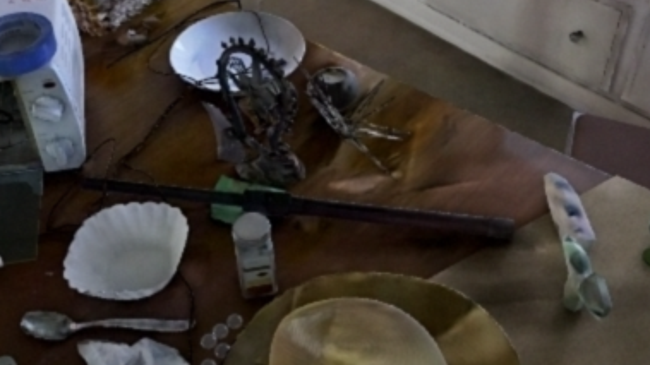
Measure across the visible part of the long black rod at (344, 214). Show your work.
Actual size ≈ 44.3 cm
Edge pixels: (164, 196), (514, 232)
Apparent size = √((514 - 164)² + (232 - 196)²) = 352 px
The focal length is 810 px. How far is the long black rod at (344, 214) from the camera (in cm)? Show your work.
Distance = focal length · actual size / apparent size = 810 · 44.3 / 352 = 101.9 cm
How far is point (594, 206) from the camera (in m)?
1.03
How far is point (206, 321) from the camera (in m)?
0.97
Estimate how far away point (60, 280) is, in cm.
104.1
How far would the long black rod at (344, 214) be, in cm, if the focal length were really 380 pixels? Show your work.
Distance = focal length · actual size / apparent size = 380 · 44.3 / 352 = 47.8 cm
